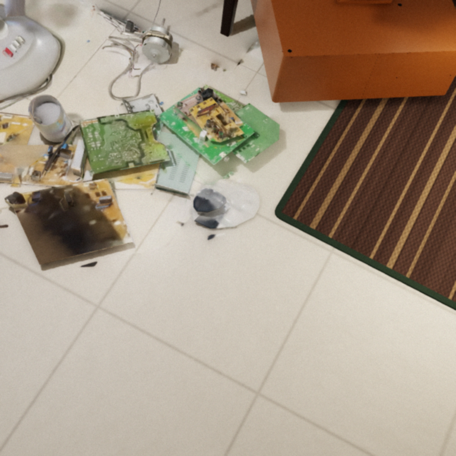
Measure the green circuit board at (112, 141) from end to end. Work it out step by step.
Real span: about 20.0 cm
Opposite edges: (85, 147), (153, 134)
Span in the image = sqrt((153 - 85)^2 + (147 - 134)^2) = 69 px
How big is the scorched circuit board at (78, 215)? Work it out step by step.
Real span: about 26.2 cm
Opposite edges: (23, 229), (118, 206)
Span in the image = sqrt((118 - 23)^2 + (229 - 206)^2) = 98 px
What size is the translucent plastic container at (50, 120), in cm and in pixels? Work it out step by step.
Real span: about 14.3 cm
Opposite edges: (35, 97), (65, 137)
Span in the image = sqrt((65 - 35)^2 + (137 - 97)^2) = 50 px
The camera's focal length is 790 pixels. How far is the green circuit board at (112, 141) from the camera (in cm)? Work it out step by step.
Distance from the camera = focal length * real span / span in the image = 790 * 20.0 / 69 = 229.0 cm
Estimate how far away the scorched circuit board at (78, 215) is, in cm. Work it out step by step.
Distance from the camera = focal length * real span / span in the image = 790 * 26.2 / 98 = 211.2 cm
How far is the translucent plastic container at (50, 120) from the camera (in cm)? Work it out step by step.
Distance from the camera = focal length * real span / span in the image = 790 * 14.3 / 50 = 225.9 cm
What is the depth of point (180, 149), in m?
2.31
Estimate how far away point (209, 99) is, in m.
2.31
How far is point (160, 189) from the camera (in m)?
2.24
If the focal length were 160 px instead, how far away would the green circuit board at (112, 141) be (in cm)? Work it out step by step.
Distance from the camera = focal length * real span / span in the image = 160 * 20.0 / 69 = 46.4 cm
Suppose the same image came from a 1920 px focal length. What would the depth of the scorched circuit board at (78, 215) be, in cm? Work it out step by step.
Distance from the camera = focal length * real span / span in the image = 1920 * 26.2 / 98 = 513.3 cm
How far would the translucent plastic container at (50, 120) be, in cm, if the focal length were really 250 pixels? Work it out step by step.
Distance from the camera = focal length * real span / span in the image = 250 * 14.3 / 50 = 71.5 cm
